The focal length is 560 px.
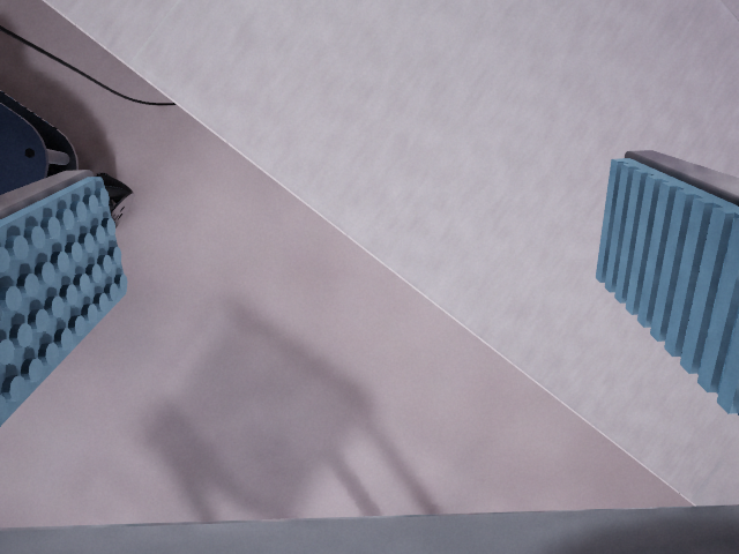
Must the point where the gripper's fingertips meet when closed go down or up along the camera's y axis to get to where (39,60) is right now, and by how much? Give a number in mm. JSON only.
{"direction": "up", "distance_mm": 368}

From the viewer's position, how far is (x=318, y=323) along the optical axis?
115.5 cm

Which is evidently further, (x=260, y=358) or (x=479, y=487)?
(x=479, y=487)

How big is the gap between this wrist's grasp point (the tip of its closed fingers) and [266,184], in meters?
1.015

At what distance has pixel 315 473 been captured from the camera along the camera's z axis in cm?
120.3

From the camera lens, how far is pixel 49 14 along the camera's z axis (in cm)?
97.7

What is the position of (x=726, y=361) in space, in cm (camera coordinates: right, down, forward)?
(4.2, 1.0, 6.5)

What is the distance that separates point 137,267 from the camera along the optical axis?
3.504 ft

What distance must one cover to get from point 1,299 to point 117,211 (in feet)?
3.143

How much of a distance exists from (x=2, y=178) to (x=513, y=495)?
1.194 meters

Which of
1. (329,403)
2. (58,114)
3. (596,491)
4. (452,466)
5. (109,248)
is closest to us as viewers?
(109,248)

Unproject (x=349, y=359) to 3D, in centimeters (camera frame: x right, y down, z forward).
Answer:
(-4.3, 17.5, 118.0)

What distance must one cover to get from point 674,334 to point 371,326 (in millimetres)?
1108

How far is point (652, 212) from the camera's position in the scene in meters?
0.082

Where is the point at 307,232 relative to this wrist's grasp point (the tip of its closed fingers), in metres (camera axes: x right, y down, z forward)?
(-0.123, -0.075, 1.011)

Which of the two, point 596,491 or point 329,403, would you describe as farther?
point 596,491

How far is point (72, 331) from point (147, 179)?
1052 mm

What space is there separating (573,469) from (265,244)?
2.952ft

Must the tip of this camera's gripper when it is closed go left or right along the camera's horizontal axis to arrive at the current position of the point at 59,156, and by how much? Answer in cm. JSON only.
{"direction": "left", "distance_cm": 46.6}

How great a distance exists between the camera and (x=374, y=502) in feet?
4.073

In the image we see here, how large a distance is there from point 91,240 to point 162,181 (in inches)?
40.97

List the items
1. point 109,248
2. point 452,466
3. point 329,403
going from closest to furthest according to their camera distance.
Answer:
1. point 109,248
2. point 329,403
3. point 452,466

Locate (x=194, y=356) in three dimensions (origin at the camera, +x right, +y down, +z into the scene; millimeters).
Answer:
(-350, 158, 1114)

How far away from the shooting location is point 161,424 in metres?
1.121

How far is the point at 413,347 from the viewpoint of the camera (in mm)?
1206

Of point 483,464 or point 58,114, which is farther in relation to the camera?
point 483,464

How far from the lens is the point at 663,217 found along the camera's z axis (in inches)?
3.07
